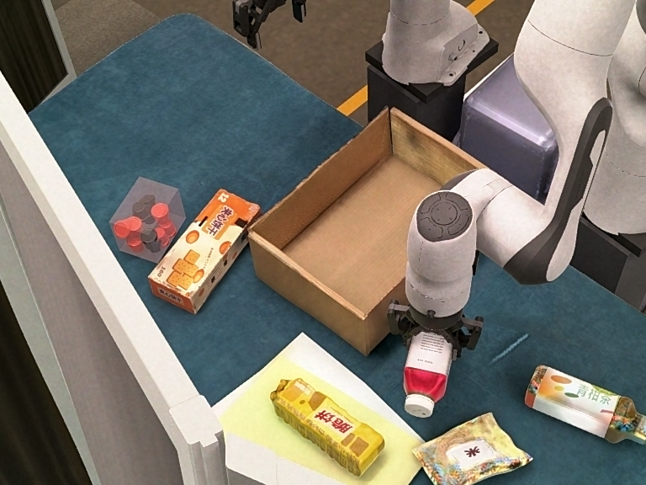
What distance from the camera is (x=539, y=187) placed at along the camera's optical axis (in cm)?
189.9

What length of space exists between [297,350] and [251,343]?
7.9 centimetres

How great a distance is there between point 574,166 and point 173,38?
1116 mm

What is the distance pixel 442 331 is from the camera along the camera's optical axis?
1.418 m

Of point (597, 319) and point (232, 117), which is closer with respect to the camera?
point (597, 319)

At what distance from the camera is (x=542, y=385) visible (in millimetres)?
1491

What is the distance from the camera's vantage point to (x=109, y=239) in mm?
1766

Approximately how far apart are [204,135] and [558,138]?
0.873 metres

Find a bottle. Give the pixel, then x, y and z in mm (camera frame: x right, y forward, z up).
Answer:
(558, 398), at (349, 1481, -232)

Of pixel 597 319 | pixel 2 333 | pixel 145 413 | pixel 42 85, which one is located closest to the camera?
pixel 145 413

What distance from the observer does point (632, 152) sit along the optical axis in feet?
5.116

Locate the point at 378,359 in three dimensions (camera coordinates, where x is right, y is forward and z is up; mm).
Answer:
(89, 1599, -189)

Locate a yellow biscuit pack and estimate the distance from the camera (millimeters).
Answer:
[329, 419], 1478 millimeters

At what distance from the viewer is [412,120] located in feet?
5.691

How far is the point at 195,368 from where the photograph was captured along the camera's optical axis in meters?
1.606

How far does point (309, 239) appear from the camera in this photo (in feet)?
5.711

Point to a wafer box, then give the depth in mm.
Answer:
(203, 258), 1667 mm

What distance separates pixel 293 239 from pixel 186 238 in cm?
18.7

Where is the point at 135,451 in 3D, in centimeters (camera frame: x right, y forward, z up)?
(-12.0, 63.1, -13.4)

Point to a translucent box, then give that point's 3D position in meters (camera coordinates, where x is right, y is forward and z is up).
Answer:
(154, 228), at (-0.286, 1.672, 0.024)

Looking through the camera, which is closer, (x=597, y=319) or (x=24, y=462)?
(x=24, y=462)
